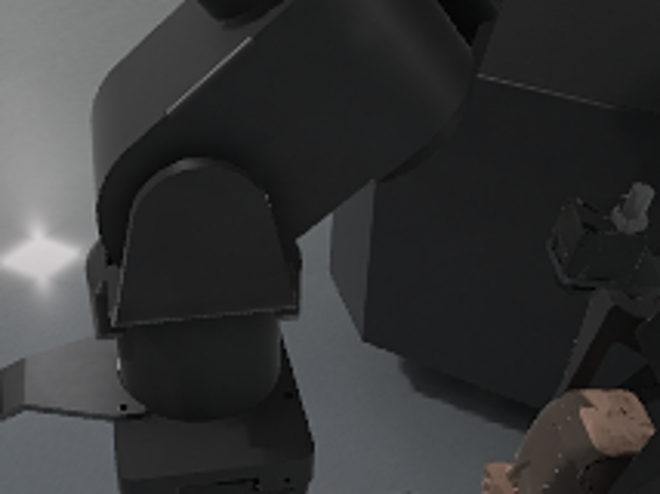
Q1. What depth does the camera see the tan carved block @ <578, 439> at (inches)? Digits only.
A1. 16.2

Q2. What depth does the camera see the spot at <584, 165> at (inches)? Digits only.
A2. 20.8

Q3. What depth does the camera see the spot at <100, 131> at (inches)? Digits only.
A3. 11.1

